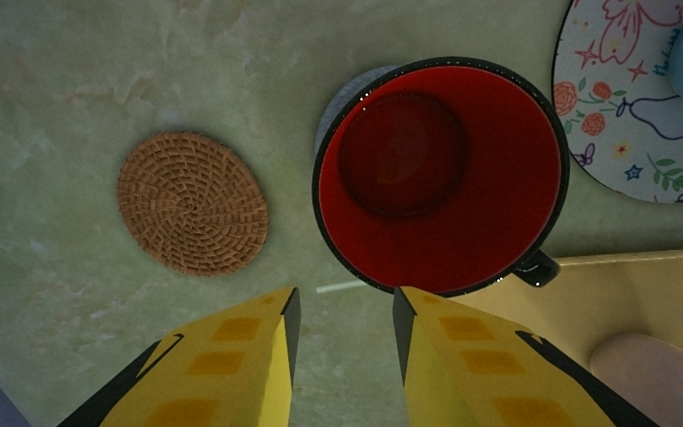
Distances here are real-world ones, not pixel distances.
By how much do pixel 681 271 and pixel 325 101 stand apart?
0.913 ft

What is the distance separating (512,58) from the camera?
0.164m

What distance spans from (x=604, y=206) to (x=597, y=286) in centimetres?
6.2

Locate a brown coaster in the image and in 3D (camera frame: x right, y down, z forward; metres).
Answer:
(173, 183), at (-0.114, -0.020, 0.192)

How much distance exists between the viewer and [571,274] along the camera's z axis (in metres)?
0.207

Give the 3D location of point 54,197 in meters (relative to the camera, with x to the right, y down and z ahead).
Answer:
(-0.210, -0.012, 0.207)

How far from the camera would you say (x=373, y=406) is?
268mm

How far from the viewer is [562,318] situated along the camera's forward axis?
0.221 m

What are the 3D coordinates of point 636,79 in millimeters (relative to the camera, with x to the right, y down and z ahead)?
(170, -77, 163)

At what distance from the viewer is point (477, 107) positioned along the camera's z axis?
0.129 meters

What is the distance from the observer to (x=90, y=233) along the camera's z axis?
0.708 feet

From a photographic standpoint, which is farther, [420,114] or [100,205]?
[100,205]

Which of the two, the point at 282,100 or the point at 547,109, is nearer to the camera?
the point at 547,109

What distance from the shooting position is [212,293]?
0.756 ft

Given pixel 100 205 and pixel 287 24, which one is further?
pixel 100 205

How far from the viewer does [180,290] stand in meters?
0.231

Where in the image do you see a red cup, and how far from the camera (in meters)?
(488, 149), 0.142 meters

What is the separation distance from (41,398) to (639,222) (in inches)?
21.43

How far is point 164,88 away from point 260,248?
0.120 meters
